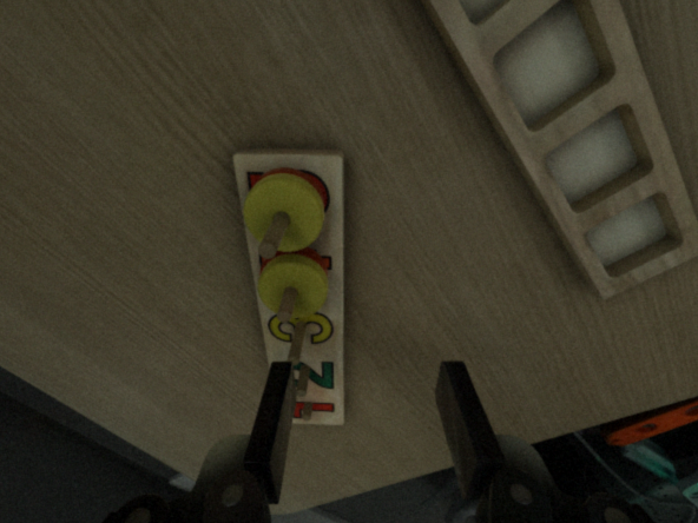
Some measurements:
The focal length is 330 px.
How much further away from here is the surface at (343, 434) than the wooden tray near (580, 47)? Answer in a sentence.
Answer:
I'd say 156 millimeters.
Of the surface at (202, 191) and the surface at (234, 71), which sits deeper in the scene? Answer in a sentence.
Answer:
That's the surface at (202, 191).
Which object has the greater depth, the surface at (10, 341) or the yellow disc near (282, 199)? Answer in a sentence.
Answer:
The surface at (10, 341) is farther.
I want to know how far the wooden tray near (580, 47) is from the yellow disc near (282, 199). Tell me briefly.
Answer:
Around 142 millimeters.
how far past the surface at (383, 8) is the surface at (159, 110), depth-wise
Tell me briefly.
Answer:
Around 23 millimeters deeper.
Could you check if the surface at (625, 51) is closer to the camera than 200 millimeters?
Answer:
Yes.
